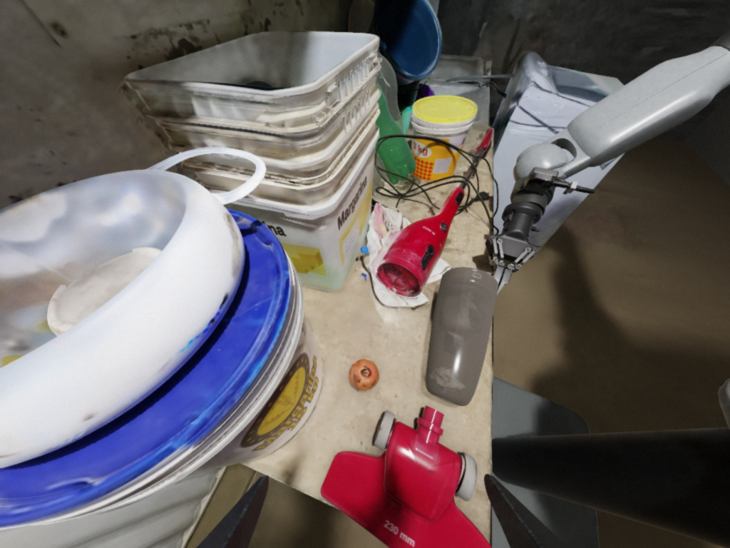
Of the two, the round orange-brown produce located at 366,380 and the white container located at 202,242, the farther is the round orange-brown produce.
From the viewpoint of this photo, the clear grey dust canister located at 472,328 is 36.7cm away.
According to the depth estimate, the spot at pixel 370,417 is 38.2cm from the camera.
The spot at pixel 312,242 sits 38.8cm from the camera.
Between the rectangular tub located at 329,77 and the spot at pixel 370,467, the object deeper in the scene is the spot at pixel 370,467.
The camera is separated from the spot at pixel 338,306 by 50.7cm.
